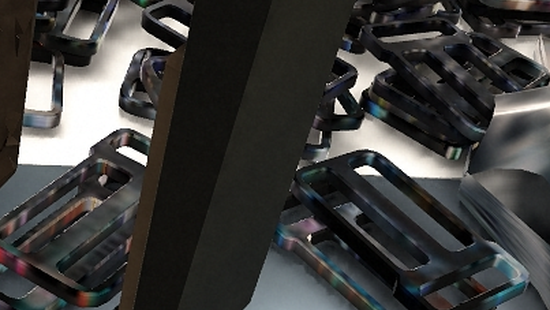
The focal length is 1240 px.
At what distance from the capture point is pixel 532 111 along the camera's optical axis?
7.90 inches

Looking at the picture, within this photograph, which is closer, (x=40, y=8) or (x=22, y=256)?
(x=22, y=256)

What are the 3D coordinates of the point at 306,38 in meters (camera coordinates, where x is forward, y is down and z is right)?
(0.126, -0.012, 0.003)

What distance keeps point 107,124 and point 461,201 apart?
0.059 m

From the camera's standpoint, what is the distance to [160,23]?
20.8 cm

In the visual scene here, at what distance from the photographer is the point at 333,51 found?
13.8 cm

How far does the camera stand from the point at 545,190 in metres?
0.210

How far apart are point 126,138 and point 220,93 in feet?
0.244

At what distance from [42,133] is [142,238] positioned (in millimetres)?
67

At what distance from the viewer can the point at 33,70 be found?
0.208 metres

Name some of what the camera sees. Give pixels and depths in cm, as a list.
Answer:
- black clip [122,205]: 17.5 cm

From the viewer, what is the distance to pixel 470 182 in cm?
19.9

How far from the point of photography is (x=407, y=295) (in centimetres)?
17.3

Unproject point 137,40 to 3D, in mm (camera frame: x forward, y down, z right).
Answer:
(223, -21, -25)

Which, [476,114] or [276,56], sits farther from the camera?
[476,114]

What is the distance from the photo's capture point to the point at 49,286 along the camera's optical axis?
0.526 feet

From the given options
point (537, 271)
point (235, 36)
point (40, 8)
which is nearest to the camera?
point (235, 36)
